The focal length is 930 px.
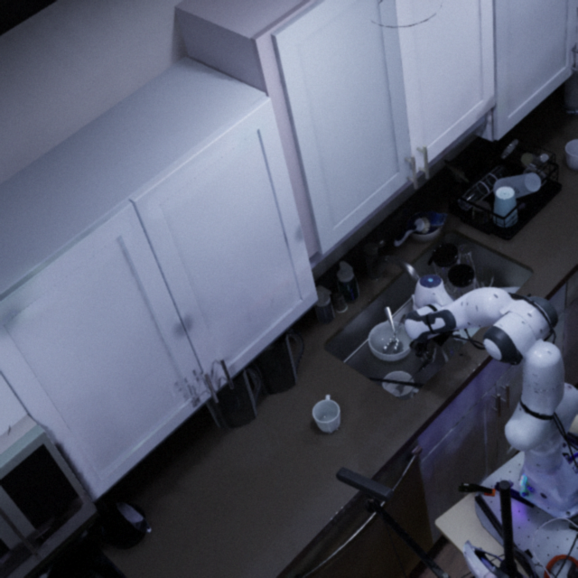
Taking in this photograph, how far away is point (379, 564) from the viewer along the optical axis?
3250mm

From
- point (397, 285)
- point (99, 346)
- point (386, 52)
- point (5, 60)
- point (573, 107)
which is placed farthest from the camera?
point (573, 107)

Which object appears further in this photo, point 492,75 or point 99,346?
point 492,75

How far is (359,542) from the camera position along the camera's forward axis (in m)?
3.051

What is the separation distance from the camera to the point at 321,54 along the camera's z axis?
2.339 meters

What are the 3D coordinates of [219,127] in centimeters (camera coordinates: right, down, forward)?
(-16.4, -38.3, 221.4)

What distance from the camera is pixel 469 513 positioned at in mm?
2939

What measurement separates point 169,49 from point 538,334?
1.221m

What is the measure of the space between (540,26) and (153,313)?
1639 millimetres

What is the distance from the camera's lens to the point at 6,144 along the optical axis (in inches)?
85.85

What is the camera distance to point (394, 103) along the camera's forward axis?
2.638 metres

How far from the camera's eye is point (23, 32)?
6.835 ft

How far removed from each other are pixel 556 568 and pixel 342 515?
649 millimetres

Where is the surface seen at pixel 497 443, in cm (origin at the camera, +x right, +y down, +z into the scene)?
(79.6, 59.2, 356.2)

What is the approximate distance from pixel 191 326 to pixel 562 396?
103.1 cm

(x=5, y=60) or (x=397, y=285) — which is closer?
(x=5, y=60)

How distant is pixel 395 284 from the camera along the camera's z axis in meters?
3.472
